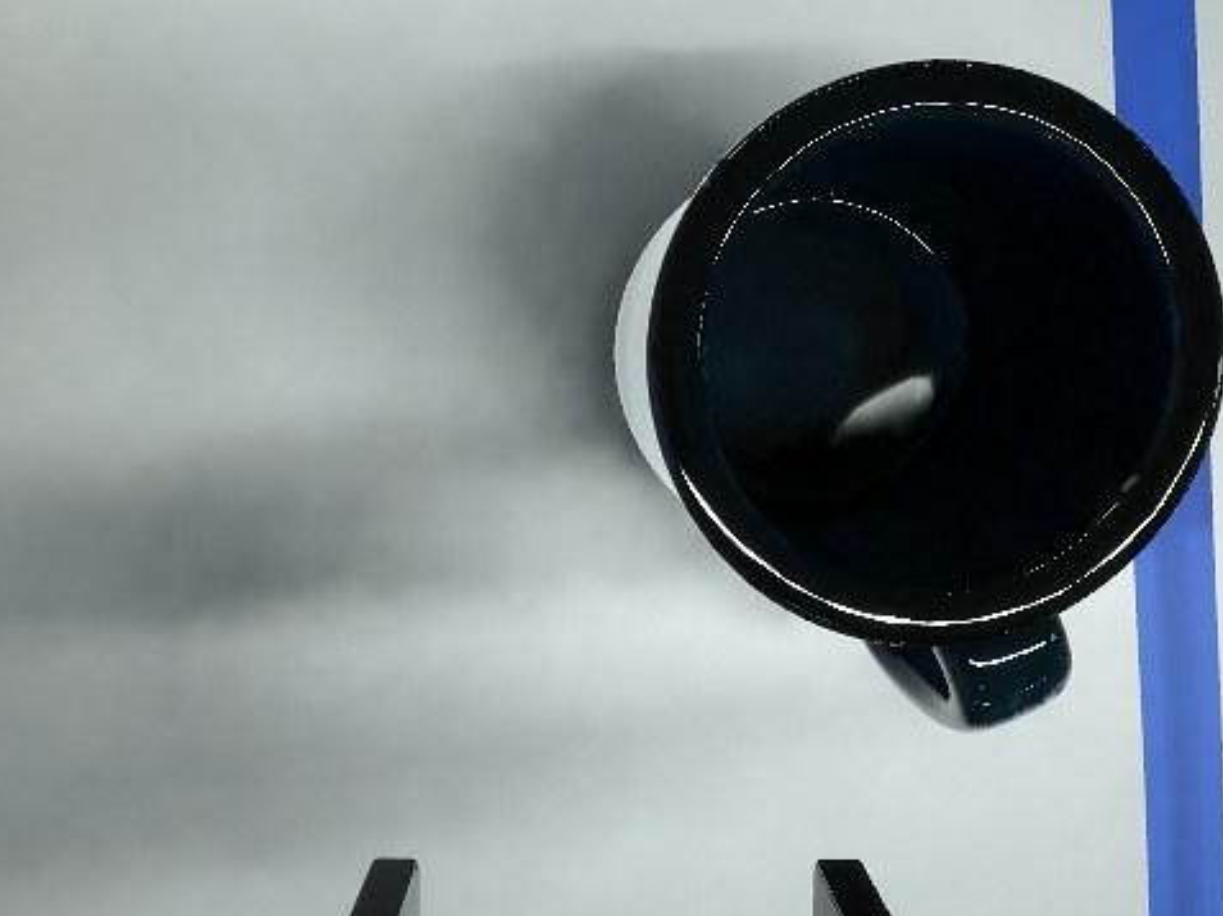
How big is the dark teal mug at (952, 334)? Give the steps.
Physical size: about 10.3 cm
Edges: (761, 593), (1114, 117)
Size in pixels = sqrt((1114 - 761)^2 + (593 - 117)^2) = 593 px
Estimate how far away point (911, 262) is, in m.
0.250
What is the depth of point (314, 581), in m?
0.260
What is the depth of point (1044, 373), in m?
0.217
